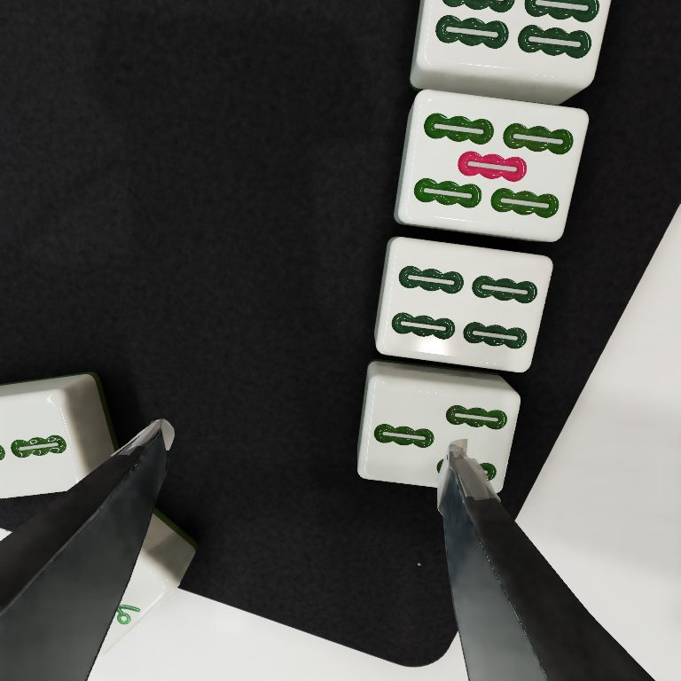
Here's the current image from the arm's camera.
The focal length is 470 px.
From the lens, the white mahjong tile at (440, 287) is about 12.7 centimeters away.
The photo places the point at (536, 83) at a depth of 11.8 centimeters.
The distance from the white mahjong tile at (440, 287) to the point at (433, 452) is 4.9 centimeters.
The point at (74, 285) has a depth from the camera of 15.4 centimeters.
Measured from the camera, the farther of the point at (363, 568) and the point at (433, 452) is the point at (363, 568).
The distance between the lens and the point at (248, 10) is 13.4 centimeters.
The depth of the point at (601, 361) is 15.8 centimeters.
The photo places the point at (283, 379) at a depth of 15.8 centimeters.
